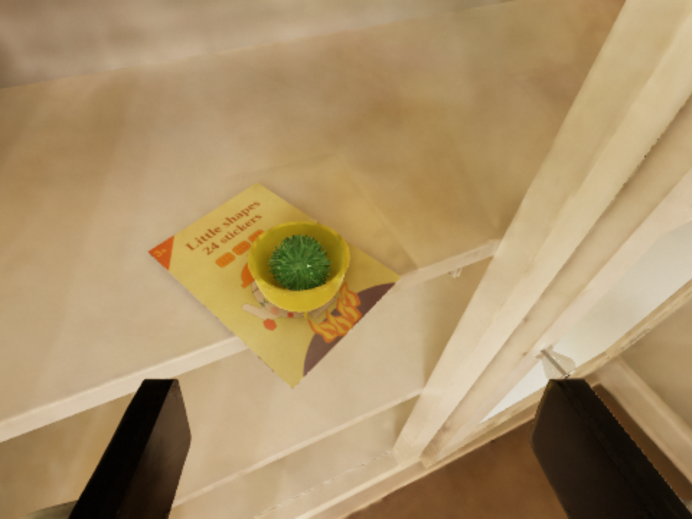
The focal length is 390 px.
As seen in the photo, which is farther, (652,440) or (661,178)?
(652,440)

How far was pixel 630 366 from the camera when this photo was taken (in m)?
0.90

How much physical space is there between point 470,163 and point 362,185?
0.341 ft

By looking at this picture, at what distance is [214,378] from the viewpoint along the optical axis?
19.95 inches

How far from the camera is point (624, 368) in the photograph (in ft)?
2.97

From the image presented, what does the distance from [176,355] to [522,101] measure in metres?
0.42

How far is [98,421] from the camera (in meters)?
0.46

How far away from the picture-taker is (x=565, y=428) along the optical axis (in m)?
0.08

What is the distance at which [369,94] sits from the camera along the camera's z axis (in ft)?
1.42

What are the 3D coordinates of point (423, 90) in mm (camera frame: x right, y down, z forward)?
(84, -189, 444)

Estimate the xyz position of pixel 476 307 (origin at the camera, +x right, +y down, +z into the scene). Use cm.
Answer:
(11.4, 4.3, 35.7)

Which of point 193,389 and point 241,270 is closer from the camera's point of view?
point 241,270

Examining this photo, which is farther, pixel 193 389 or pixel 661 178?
pixel 193 389

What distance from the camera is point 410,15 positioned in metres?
0.57

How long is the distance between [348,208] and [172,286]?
144 millimetres

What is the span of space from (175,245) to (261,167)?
10.9cm

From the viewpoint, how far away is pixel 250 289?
25.5 centimetres

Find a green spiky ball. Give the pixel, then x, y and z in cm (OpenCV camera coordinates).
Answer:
[289,261], at (-3.5, 0.1, 23.4)
